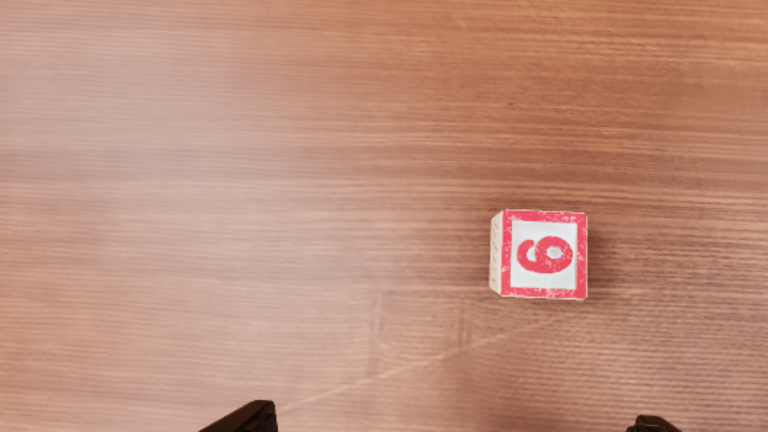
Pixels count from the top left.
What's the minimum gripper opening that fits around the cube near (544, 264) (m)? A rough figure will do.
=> Side to side, the width of the cube near (544, 264) is about 0.04 metres.
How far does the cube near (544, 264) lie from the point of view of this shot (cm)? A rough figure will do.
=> Looking through the camera, the cube near (544, 264) is about 14 centimetres away.
